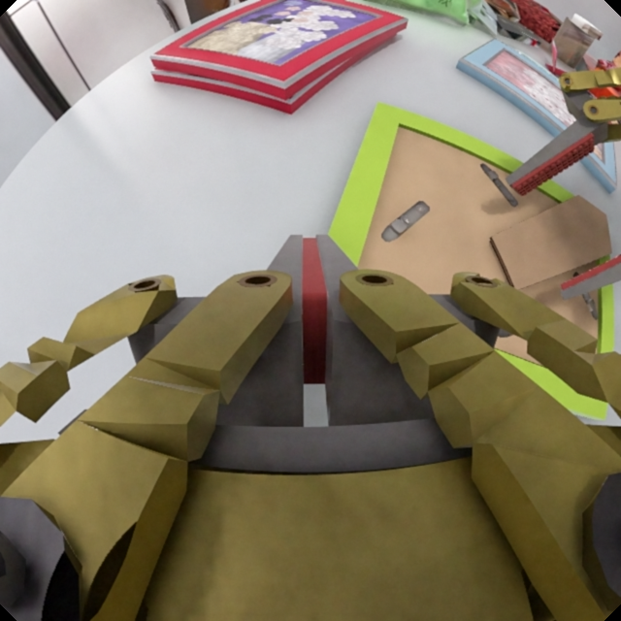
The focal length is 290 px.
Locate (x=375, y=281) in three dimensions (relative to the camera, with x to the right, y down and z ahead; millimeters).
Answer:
(10, -5, 47)

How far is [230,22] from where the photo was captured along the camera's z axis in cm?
19.3

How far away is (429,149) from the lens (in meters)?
0.162

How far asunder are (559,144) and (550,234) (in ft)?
0.236

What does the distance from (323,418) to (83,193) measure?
237 millimetres

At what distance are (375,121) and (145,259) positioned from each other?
17.1 centimetres

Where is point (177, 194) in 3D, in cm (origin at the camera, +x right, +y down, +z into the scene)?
(-8.6, -7.5, 16.7)

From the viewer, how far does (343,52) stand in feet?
0.567

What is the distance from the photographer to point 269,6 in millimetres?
206

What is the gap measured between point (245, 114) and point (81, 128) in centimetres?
18.6

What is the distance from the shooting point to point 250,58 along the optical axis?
166 millimetres

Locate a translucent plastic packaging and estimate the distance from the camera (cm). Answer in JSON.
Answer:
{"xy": [485, 25], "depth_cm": 24.4}

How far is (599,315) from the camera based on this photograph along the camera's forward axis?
13.8cm

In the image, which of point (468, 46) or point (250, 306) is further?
point (468, 46)

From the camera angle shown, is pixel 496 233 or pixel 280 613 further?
pixel 496 233

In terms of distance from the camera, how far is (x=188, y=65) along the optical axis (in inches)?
6.81

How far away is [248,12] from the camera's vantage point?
197 mm
